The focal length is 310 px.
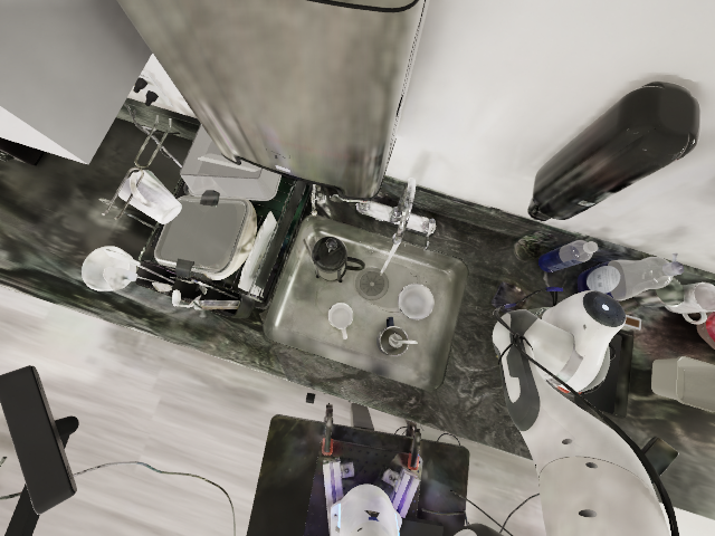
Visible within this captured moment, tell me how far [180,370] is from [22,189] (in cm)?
106.5

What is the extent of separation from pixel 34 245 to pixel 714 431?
6.558 ft

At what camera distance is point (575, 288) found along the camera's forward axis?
922 mm

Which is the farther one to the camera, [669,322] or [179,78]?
[669,322]

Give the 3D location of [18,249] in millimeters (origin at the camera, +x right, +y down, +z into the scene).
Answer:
(-984, -53, 889)

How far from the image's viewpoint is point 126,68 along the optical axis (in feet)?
1.556

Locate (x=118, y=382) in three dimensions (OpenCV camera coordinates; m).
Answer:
(-1.262, 0.606, 1.620)

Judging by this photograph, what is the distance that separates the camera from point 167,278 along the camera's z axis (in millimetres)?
796

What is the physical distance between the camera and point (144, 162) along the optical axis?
37.89 inches

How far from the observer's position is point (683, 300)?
84.4 centimetres

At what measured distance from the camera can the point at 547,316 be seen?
63.3cm

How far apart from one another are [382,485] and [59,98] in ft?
3.508

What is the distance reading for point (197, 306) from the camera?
2.328ft

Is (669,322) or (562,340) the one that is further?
(669,322)

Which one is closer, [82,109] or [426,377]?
[82,109]

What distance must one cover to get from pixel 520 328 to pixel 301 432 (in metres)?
0.699

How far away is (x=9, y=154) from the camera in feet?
2.928
